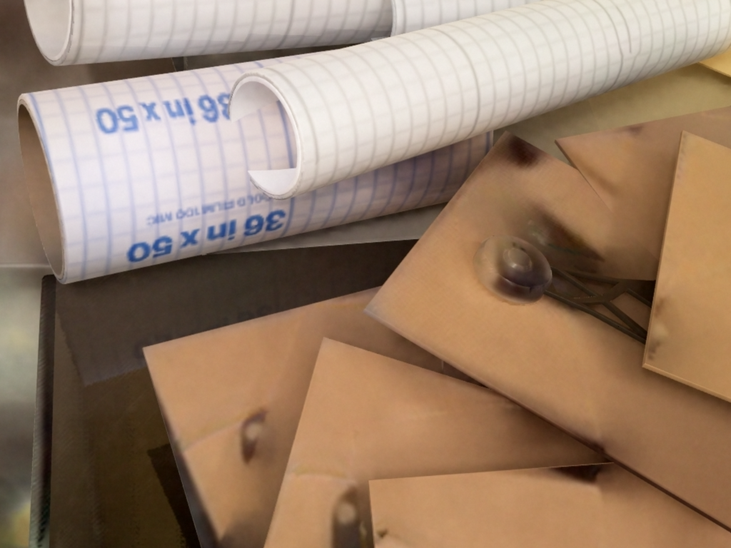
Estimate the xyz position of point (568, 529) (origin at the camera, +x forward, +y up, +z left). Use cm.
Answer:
(37.0, -9.0, -7.2)

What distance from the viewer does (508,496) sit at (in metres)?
0.372

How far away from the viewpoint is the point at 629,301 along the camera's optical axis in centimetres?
43.4

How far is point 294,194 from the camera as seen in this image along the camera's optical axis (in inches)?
16.71

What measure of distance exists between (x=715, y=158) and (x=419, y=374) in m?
0.184

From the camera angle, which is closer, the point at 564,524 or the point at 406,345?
the point at 564,524

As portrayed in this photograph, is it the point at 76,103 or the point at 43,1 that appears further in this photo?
the point at 43,1

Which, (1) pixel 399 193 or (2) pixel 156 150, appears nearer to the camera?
(2) pixel 156 150

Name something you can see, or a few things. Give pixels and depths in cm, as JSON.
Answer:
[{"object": "white grid-lined roll", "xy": [594, 52], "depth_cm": 50.7}]

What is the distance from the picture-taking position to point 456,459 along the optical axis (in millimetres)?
398

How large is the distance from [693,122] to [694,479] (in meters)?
0.221

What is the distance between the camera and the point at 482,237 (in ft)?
1.428

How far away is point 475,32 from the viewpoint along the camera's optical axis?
1.548 feet

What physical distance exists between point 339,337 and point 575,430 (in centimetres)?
10.9

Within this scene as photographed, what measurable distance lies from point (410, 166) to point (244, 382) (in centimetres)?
13.2

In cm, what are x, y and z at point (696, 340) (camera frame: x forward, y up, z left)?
(40.4, -2.6, -12.8)

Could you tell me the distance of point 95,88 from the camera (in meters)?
0.440

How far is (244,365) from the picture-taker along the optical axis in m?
0.418
